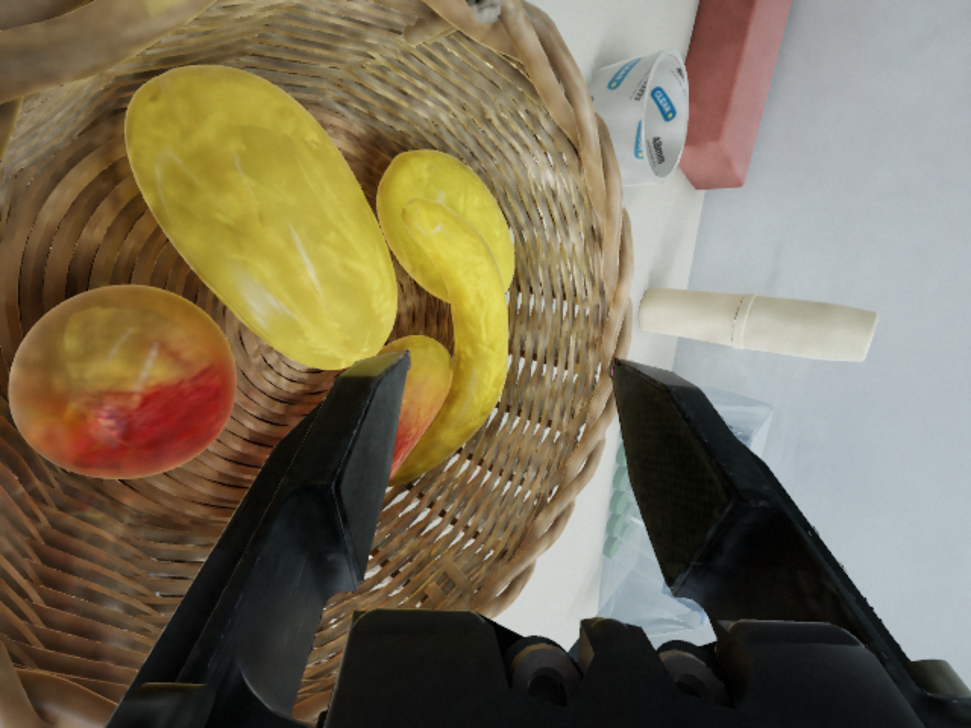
What advance is still needed to bring the fingertips level with the yellow banana at 478,389? Roughly is fine.
Answer: Approximately 5 centimeters
Would lining up on the cream cylinder at 715,322 mean heading right?
Answer: Yes
left shift needed to align gripper with the yellow fruit at 290,284?
Answer: Yes
Is the arm lined up on pixel 276,123, give or take 4 centimeters?
Answer: No
I need to center on pixel 647,82. Shift left or right?
Answer: Right
What distance along the pointing axis separates the jaws from pixel 647,82? Roughly is fine.
Answer: Approximately 23 centimeters
Pixel 549,580 - right of the hand or not?
Answer: Yes
how far till the fingertips are even with the cream cylinder at 715,322
Roughly is fine.
Answer: Approximately 26 centimeters
